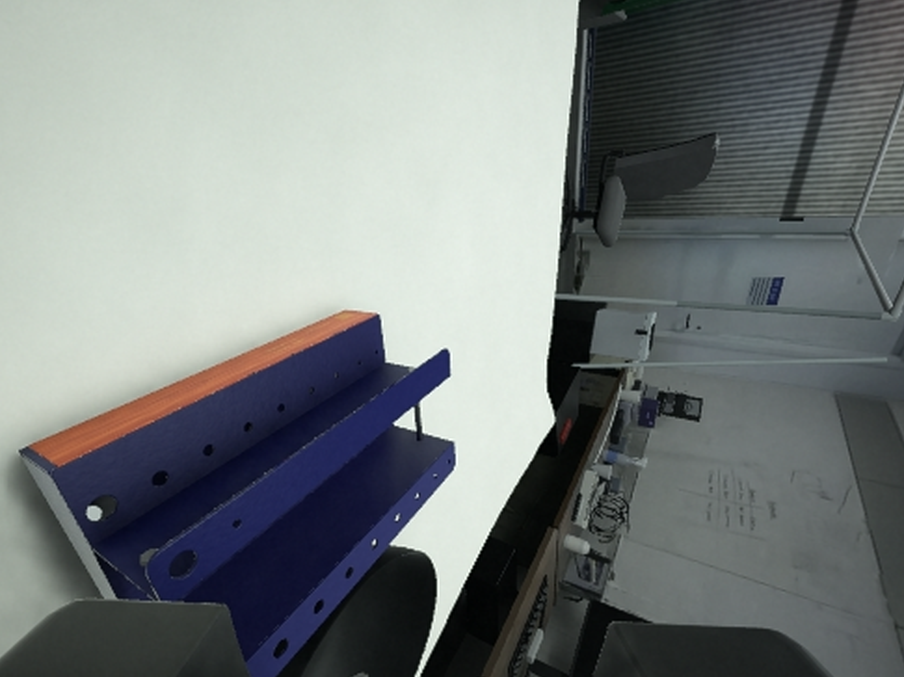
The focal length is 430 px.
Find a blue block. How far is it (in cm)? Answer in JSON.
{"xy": [300, 480], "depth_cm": 17.7}
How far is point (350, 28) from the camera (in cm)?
26.0
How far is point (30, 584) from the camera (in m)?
0.175
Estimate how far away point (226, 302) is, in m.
0.225
